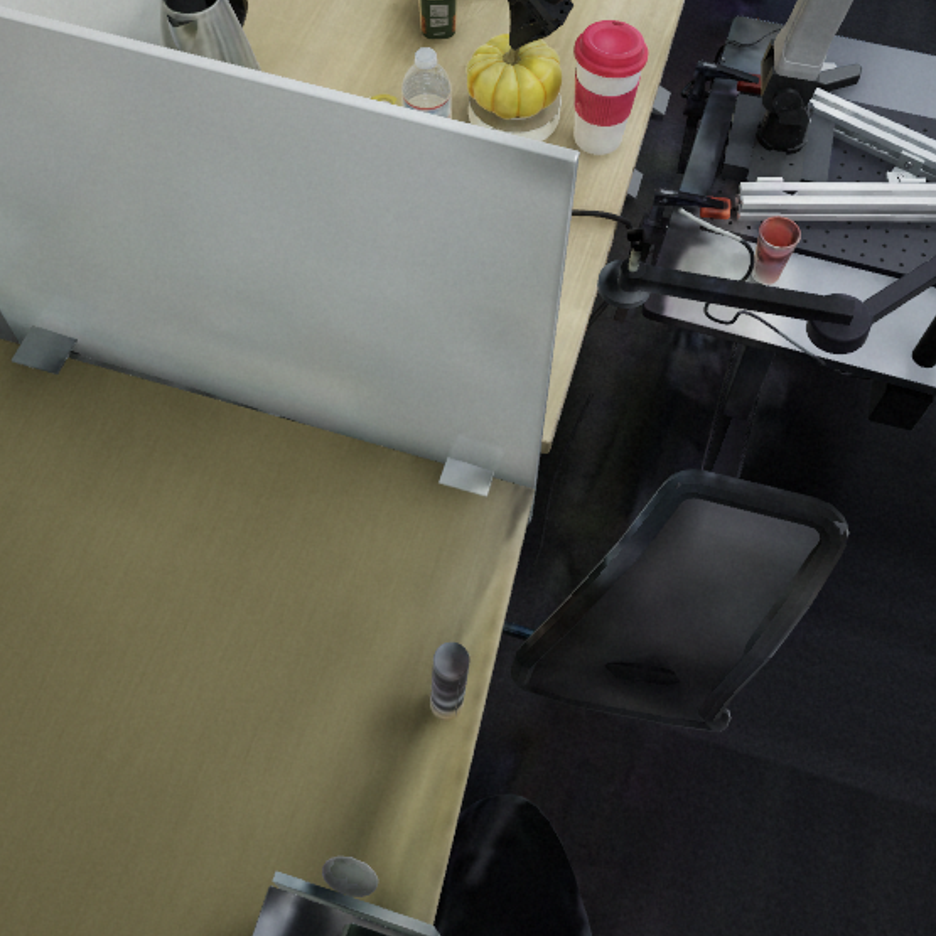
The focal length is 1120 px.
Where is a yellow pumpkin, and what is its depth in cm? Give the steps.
Location: (513, 88)
Edge pixels: (467, 76), (561, 76)
Size in the image = 561 - 467 = 94 px
Physical size: about 12.8 cm
Distance from the camera = focal length * physical size / size in the image = 1120 * 12.8 / 94 = 152.5 cm
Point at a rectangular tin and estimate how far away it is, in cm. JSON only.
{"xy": [432, 0], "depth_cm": 163.7}
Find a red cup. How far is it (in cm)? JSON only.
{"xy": [771, 240], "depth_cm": 147.8}
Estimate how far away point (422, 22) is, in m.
1.682
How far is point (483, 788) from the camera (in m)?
1.843
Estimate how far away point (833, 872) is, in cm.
177.1
